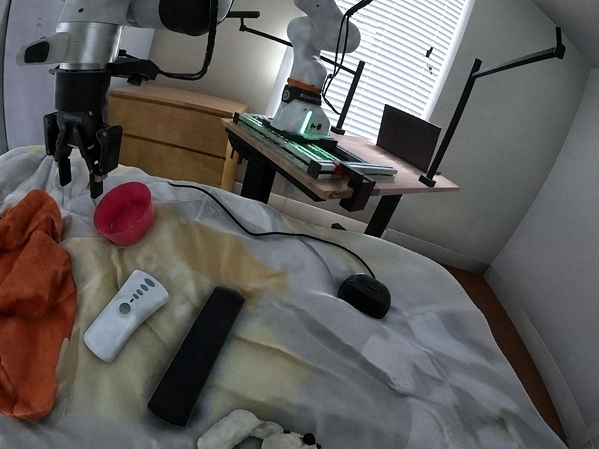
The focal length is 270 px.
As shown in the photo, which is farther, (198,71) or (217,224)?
(198,71)

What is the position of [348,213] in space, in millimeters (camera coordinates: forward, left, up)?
(2025, -377, 88)

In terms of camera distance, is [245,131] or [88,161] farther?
[245,131]

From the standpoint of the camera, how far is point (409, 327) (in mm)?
417

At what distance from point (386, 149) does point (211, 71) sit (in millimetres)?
1263

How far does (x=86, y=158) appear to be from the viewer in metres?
0.248

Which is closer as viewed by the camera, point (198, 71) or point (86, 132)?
point (86, 132)

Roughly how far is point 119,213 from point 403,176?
96.9cm

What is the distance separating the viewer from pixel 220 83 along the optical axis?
1.579m

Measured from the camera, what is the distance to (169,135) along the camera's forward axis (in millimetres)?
1290

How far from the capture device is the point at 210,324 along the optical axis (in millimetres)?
315

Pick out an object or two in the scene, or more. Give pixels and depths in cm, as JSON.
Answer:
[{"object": "black cable", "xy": [329, 242], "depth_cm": 58.3}, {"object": "pinkish-red bowl", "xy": [126, 216], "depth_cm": 42.9}, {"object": "dresser drawer", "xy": [189, 134], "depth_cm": 129.3}, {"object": "black rectangular panel", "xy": [397, 140], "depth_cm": 132.5}, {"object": "black bar", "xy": [184, 394], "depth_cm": 23.2}, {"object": "white remote", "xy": [145, 290], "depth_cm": 29.5}]

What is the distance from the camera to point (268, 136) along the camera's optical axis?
786 millimetres

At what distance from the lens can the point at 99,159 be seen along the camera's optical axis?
0.272 m

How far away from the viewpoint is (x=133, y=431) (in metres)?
0.182

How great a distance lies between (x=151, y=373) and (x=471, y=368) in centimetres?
49.0

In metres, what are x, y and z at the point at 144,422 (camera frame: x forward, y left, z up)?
(0.199, 0.171, -0.219)

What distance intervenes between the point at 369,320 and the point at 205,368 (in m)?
0.262
